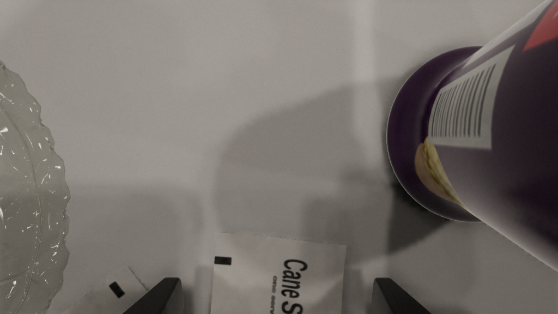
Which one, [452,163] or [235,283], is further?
[235,283]

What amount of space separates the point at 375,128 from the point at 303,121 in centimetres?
2.1

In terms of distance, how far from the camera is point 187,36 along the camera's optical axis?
10.9cm

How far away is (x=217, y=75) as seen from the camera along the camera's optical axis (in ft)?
0.36

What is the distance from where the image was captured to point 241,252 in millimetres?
111

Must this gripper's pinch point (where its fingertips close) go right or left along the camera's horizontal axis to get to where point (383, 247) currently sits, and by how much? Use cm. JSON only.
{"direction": "right", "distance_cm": 3.2}

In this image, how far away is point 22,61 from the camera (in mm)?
110

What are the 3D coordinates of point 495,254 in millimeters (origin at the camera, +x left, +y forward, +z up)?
(-64, 111, -29)

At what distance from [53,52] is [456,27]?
118 millimetres

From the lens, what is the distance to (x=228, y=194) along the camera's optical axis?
0.365 ft

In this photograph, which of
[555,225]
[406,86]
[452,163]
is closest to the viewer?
[555,225]

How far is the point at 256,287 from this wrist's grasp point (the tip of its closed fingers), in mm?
10

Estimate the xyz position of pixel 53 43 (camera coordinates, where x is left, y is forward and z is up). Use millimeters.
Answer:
(66, 110, 33)

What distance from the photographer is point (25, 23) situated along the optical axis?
110 millimetres

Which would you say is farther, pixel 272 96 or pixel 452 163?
pixel 272 96

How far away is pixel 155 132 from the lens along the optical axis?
11.1 cm

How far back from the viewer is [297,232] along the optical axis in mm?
112

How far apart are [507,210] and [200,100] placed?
8.3 centimetres

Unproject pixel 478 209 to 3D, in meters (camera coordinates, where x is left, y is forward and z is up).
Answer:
(-0.035, 0.066, -0.009)

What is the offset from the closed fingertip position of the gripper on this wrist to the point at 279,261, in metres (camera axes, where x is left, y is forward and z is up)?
(-0.001, 0.008, 0.007)

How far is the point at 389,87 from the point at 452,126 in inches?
1.76

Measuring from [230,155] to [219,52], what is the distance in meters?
0.03

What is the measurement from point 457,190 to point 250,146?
5.8 cm

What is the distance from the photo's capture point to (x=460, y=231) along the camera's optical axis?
111mm

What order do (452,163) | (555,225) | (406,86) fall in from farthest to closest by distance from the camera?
(406,86), (452,163), (555,225)

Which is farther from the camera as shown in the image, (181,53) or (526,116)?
(181,53)
